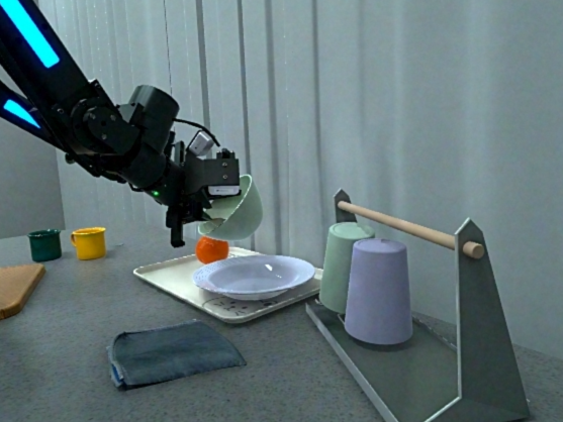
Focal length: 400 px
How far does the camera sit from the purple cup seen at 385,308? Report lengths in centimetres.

47.1 centimetres

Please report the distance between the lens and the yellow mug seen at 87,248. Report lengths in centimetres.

99.6 centimetres

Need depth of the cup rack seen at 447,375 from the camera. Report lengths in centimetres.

42.7 centimetres

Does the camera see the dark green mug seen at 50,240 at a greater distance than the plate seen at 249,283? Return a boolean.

true

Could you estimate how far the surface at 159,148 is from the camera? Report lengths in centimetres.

48.7 centimetres

